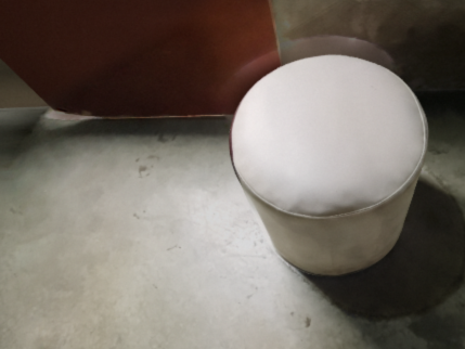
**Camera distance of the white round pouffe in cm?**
approx. 81.0 cm

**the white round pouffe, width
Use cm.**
approx. 40.1 cm

